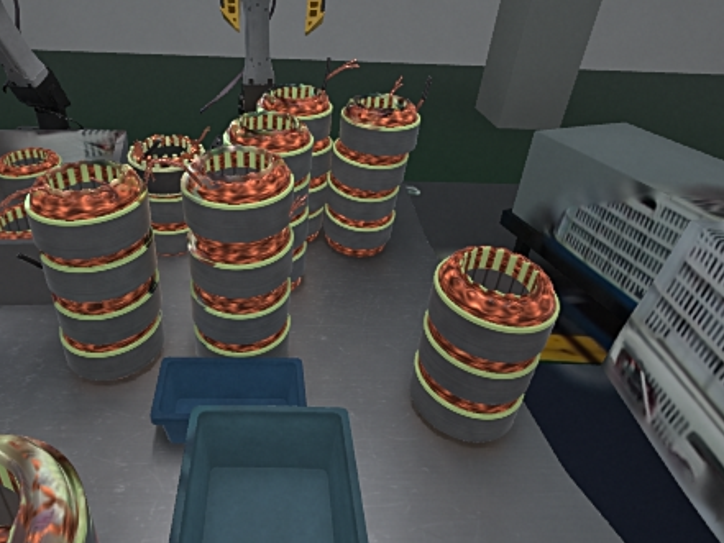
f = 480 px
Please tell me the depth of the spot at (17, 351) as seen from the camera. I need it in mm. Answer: Approx. 539mm
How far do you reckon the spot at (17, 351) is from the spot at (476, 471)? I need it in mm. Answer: Approx. 528mm
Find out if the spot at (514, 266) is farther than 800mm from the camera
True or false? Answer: False
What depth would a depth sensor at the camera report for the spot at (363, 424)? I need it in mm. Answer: Approx. 544mm
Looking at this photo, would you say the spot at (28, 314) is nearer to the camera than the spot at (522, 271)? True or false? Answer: False
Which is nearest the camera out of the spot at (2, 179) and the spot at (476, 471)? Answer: The spot at (476, 471)
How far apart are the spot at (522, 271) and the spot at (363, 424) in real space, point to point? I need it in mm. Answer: Approx. 229mm
